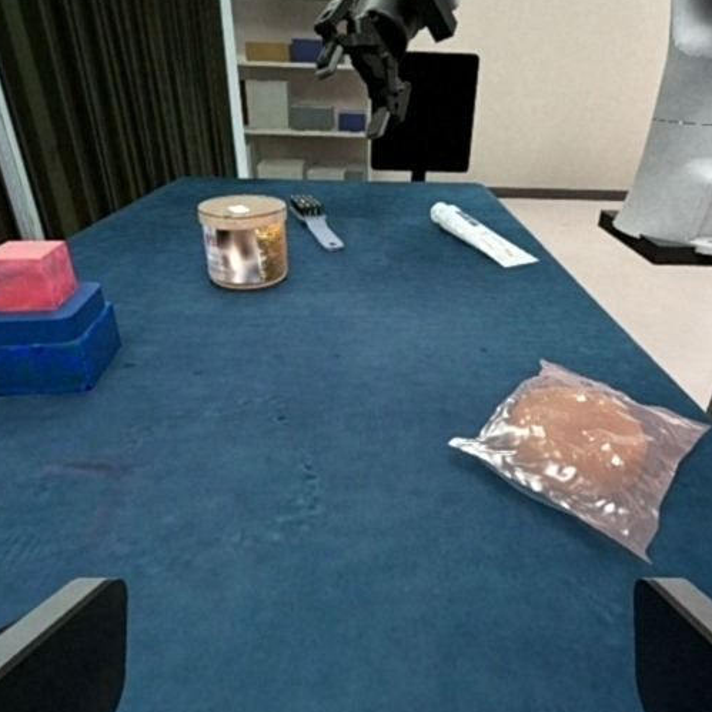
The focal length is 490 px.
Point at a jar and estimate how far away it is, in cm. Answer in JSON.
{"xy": [261, 254], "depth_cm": 47.6}
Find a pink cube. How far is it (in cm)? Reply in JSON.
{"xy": [19, 283], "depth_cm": 30.6}
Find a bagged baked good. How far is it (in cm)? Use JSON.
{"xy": [537, 450], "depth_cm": 25.5}
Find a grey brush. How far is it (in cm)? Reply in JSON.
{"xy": [306, 214], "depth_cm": 70.6}
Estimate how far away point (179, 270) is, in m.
0.527
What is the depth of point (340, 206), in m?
0.799
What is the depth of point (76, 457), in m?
0.274
